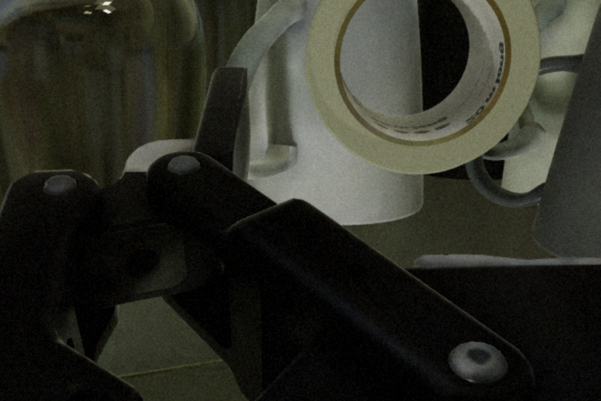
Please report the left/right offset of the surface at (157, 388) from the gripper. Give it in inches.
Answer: left 4.9 inches
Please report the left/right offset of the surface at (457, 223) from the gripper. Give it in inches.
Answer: right 3.8 inches
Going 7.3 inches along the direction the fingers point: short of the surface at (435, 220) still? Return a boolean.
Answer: true
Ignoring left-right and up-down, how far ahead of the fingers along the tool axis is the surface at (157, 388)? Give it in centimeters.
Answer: 18.3 centimeters
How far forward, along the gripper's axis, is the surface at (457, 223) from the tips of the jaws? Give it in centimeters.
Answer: 32.0 centimeters
